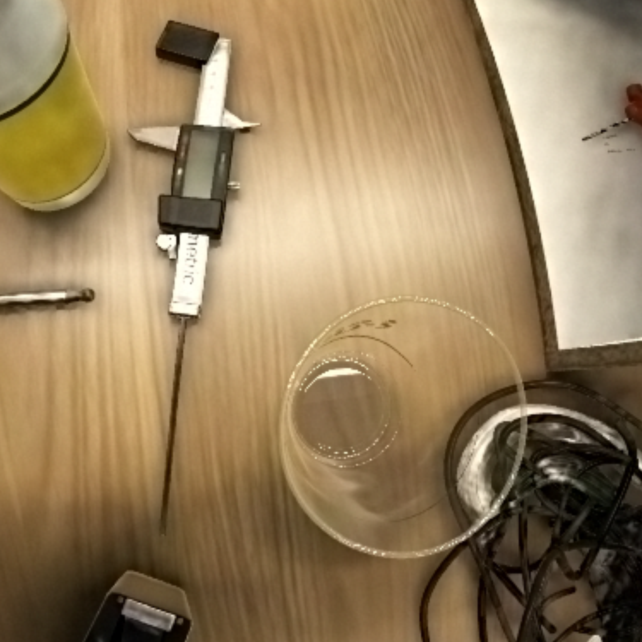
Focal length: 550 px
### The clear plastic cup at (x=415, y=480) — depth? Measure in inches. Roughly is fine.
10 inches.

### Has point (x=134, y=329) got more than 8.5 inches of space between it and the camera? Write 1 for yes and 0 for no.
1

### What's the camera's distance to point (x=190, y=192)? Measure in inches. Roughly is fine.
11 inches.

